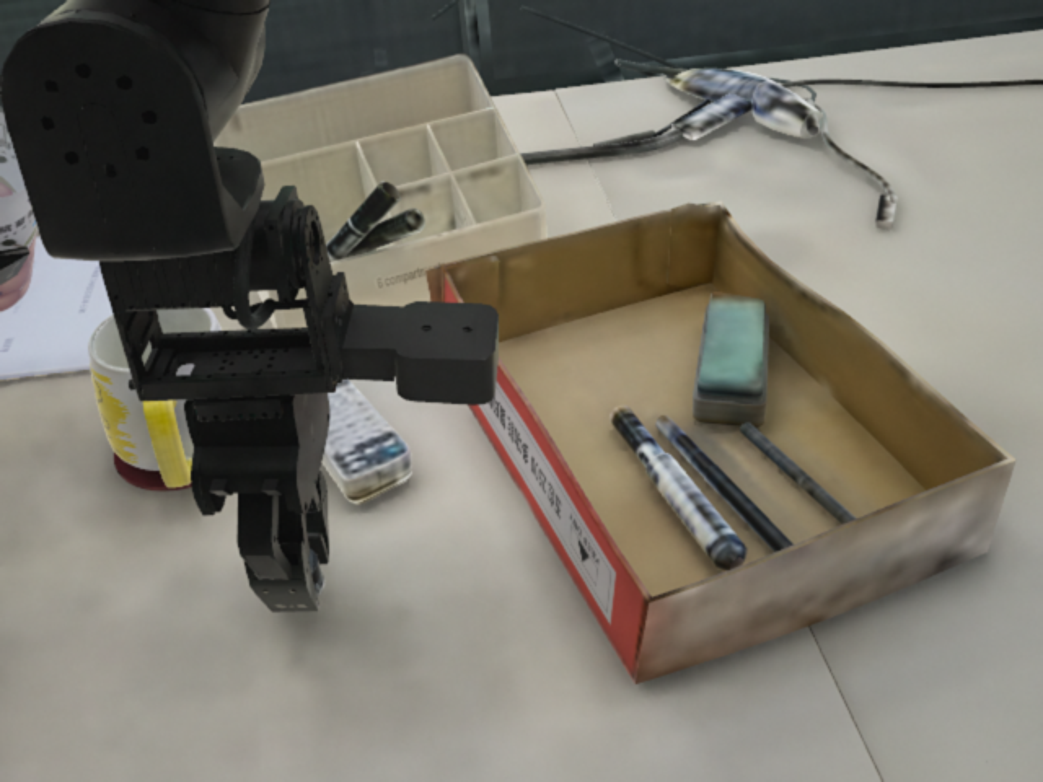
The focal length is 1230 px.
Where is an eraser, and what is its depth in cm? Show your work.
Location: (719, 359)
Edges: (699, 356), (767, 362)
Apparent span = √((767 - 699)² + (362 - 356)²) = 68 px
Real span ≈ 4.5 cm
Distance = focal length · real span / apparent span = 1230 · 4.5 / 68 = 81.4 cm
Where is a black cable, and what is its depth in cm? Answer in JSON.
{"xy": [618, 149], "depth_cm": 111.9}
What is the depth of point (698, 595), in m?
0.62
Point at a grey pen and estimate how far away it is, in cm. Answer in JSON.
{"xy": [815, 487], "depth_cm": 75.0}
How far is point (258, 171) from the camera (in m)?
0.55
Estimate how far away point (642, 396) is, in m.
0.84
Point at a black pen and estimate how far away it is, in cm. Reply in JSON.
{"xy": [729, 494], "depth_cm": 74.9}
